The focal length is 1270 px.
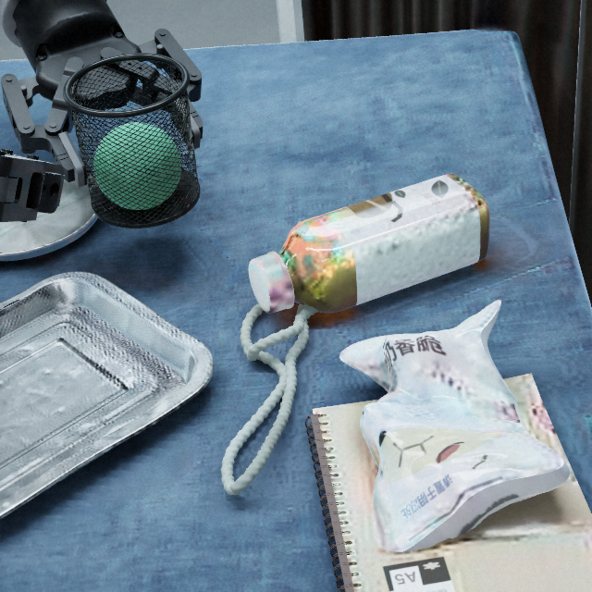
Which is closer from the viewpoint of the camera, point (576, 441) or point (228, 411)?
point (576, 441)

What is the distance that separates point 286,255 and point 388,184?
0.616 feet

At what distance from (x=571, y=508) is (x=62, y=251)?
0.47 meters

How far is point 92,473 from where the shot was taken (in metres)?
0.81

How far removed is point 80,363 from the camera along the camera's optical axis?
2.930 ft

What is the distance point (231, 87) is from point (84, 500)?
21.30 inches

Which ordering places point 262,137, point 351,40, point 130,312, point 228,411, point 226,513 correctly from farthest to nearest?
point 351,40
point 262,137
point 130,312
point 228,411
point 226,513

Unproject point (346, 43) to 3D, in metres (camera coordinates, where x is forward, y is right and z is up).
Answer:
(1.267, 0.050, 0.251)

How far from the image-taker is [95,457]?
79.1 cm

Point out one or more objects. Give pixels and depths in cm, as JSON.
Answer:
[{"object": "drink bottle", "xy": [413, 230], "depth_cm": 89.8}, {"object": "white snack bag", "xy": [459, 450], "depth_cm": 73.0}, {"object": "braided cord", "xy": [303, 313], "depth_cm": 89.7}, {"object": "black mesh pen cup", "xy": [186, 195], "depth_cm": 94.4}]

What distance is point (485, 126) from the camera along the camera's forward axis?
111.3 cm

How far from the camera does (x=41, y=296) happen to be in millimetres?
940

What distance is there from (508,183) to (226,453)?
373 millimetres

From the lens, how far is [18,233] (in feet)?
3.40

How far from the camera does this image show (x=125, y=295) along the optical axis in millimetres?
924

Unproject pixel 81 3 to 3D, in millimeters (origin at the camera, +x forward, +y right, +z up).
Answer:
(962, -162, 221)

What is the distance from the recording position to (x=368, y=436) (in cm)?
77.1

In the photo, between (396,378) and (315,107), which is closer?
(396,378)
